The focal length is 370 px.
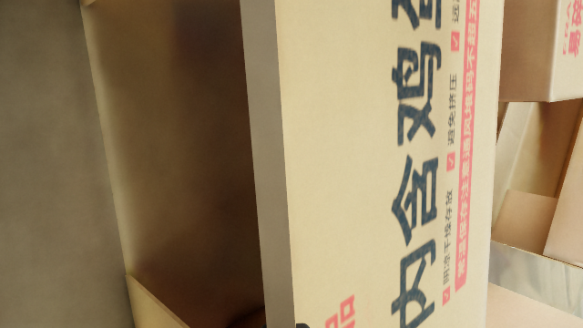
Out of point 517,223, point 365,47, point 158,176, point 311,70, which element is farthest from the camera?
point 517,223

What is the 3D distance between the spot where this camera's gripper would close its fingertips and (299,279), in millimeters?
129

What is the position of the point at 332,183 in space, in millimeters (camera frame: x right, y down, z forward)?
(26, 13, 241)

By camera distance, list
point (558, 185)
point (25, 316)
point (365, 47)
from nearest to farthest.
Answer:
point (365, 47) → point (25, 316) → point (558, 185)

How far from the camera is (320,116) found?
0.23 metres

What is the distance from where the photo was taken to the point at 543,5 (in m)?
0.47

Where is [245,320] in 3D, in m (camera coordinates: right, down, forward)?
(-0.073, 0.247, 0.592)

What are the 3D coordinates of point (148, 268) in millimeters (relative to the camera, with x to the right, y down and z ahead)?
(-184, 133, 478)

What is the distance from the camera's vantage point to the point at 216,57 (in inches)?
20.10

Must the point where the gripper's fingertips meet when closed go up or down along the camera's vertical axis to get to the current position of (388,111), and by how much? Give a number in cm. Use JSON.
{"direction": "up", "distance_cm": 8.8}

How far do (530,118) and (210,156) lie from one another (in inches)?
38.73

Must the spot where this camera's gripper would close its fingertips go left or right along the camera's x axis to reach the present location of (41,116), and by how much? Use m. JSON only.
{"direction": "left", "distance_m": 0.245}

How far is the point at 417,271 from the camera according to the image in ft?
1.11

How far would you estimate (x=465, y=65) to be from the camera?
355mm

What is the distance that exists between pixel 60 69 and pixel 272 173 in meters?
0.41

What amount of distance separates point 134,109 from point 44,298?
22.1cm

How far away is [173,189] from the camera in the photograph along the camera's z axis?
49.0 centimetres

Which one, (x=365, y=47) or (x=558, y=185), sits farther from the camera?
(x=558, y=185)

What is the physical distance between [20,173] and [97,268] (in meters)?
0.14

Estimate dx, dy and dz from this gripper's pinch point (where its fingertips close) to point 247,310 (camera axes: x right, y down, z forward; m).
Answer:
(-0.070, 0.187, 0.500)

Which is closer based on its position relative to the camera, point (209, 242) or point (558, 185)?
point (209, 242)

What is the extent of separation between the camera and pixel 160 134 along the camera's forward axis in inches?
18.46

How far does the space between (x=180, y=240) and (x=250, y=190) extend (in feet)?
0.42

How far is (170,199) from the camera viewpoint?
19.23 inches

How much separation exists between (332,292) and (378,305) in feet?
0.21

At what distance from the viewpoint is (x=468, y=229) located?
16.07 inches

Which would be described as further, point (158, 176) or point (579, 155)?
point (579, 155)
